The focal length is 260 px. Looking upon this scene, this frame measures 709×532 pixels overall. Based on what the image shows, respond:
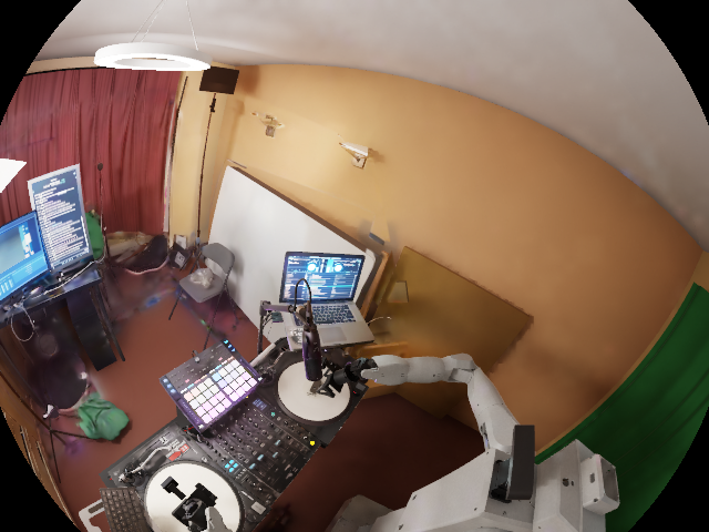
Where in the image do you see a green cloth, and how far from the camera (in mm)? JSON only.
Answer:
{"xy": [105, 427], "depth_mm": 908}

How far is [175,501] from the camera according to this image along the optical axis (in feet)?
1.376

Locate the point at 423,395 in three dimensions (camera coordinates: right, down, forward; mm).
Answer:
(599, 1116, 2032)

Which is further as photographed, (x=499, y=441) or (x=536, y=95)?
(x=536, y=95)

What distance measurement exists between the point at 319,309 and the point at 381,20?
1266 millimetres

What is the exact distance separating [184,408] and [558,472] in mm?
1052

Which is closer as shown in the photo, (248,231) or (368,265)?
(368,265)

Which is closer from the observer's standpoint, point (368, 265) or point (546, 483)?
point (546, 483)

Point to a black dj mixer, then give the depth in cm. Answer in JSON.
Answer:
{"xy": [249, 459], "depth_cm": 65.1}

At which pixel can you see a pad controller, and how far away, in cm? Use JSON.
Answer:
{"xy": [199, 382], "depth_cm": 74.3}

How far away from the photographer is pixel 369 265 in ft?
5.106

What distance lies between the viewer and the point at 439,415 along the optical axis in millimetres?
2006

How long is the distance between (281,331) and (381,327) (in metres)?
0.842

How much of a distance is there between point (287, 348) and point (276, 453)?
522 millimetres

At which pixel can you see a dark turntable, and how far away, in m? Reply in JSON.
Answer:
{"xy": [149, 467], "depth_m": 0.476}

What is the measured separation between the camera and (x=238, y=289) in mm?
2465

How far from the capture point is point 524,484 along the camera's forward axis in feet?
0.871

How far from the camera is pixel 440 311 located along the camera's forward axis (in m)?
1.762

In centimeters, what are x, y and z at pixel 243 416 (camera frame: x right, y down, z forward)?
(-39.8, 53.6, 77.5)

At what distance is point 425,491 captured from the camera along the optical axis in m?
0.567

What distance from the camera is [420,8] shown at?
21.53 inches
